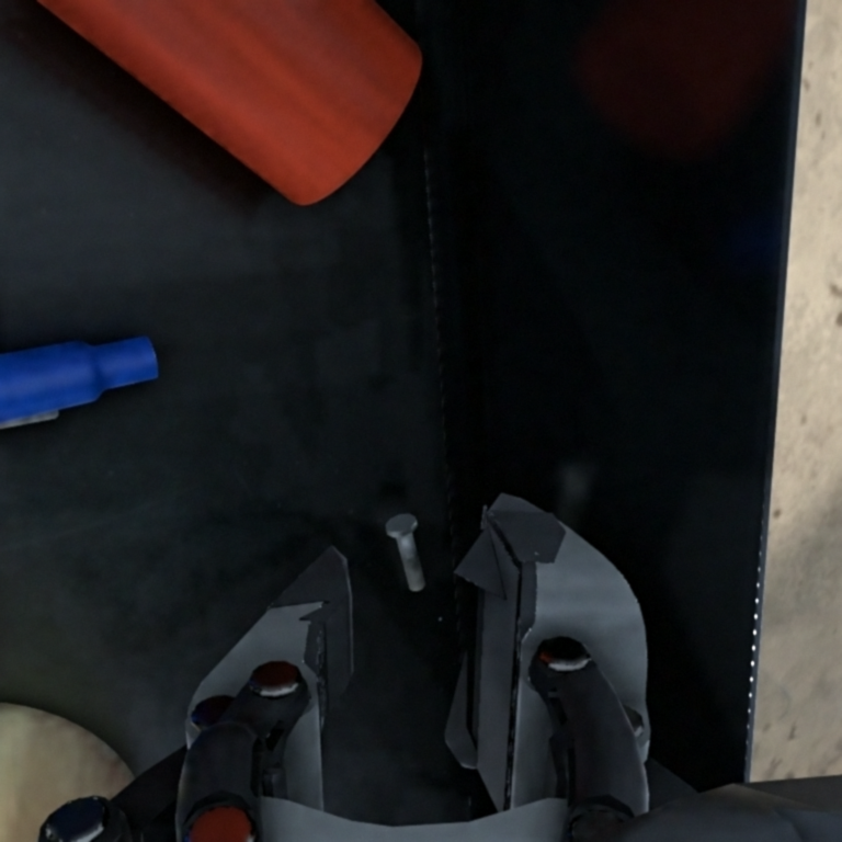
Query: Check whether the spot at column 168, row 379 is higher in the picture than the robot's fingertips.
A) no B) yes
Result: B) yes
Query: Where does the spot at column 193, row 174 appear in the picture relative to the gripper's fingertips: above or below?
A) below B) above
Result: B) above
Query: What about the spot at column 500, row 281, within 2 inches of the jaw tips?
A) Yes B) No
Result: B) No
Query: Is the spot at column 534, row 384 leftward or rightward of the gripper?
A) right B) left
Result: A) right
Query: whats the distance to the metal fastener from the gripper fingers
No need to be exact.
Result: 1 inch
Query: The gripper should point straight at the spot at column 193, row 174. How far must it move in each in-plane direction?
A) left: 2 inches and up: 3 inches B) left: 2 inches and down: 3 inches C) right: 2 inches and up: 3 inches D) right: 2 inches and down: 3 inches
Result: A) left: 2 inches and up: 3 inches
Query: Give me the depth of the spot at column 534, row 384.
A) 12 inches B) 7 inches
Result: B) 7 inches
